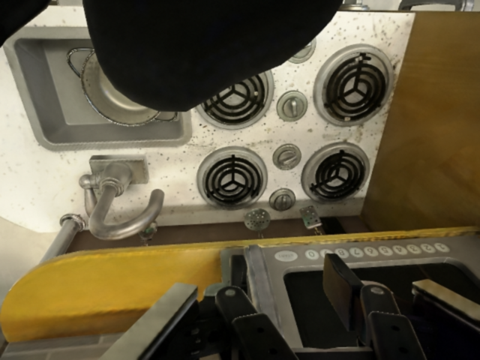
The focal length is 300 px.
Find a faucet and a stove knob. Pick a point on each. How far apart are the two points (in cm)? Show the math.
Faucet: at (122, 173), depth ~ 48.2 cm
Stove knob: at (295, 110), depth ~ 48.9 cm
Difference across the image ~ 30.0 cm
Depth difference = 48.9 - 48.2 = 0.7 cm
Distance = sqrt(difference across the image**2 + depth difference**2) = sqrt(30.0**2 + 0.7**2) = 30.0 cm
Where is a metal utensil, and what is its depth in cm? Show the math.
Position in the image: (249, 217)
Edge pixels: (244, 217), (267, 226)
Span in pixels = sqrt((267 - 244)**2 + (226 - 217)**2) = 25 px
Physical span ~ 4.5 cm
Distance = focal length * physical span / span in pixels = 300 * 4.5 / 25 = 54.0 cm
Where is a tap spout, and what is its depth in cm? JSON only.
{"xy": [99, 215], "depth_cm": 39.7}
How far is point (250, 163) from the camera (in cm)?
53.5
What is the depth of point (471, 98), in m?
0.364
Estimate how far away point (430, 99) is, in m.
0.430
